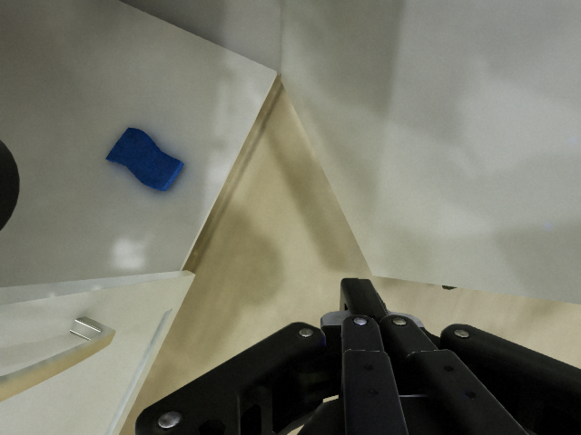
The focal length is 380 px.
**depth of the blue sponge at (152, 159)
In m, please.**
~0.661 m

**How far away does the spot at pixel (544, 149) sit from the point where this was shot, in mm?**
~202 mm

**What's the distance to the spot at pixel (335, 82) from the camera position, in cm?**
~46.1 cm

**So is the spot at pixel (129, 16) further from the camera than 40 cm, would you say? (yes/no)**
yes

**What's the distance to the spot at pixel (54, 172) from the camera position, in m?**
~0.677 m

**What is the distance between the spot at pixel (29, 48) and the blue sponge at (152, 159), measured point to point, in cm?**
~32.8 cm

